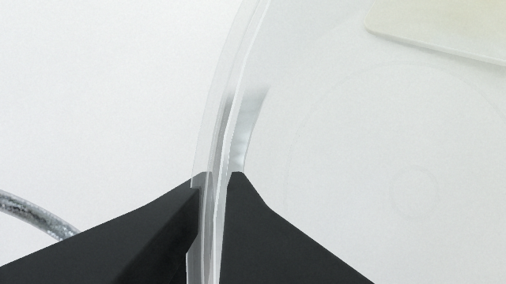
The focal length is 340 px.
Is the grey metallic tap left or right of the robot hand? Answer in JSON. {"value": "left"}
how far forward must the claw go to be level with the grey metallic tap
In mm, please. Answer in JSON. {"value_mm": 158}
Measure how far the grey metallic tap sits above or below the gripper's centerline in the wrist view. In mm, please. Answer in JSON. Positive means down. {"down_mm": 139}
